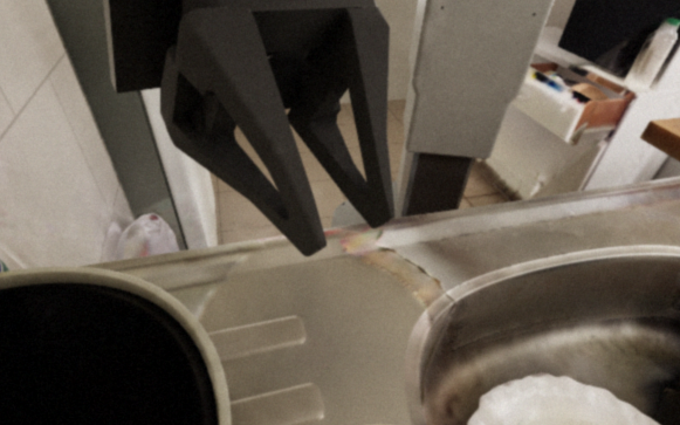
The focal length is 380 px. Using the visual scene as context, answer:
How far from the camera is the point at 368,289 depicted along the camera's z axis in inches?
13.62

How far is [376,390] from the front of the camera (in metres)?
0.273

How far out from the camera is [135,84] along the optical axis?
6.22 inches

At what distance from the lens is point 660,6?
4.161ft

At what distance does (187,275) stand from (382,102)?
0.271m

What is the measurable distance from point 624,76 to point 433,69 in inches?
46.71

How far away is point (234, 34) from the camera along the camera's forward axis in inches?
4.39

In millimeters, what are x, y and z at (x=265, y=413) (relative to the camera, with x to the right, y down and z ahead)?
(-52, 139, 255)

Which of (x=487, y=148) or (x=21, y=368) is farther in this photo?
(x=487, y=148)

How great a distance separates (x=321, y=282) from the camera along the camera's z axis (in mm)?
350

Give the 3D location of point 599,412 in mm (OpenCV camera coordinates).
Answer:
(244, 189, 352)

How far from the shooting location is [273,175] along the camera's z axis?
0.127 m

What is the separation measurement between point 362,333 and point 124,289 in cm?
17.9

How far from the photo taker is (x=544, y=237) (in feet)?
1.364

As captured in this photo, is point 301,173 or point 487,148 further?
point 487,148

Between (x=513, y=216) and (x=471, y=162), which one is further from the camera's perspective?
(x=471, y=162)

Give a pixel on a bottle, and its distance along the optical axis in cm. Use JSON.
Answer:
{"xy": [654, 47], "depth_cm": 123.0}

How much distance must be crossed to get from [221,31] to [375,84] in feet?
0.194
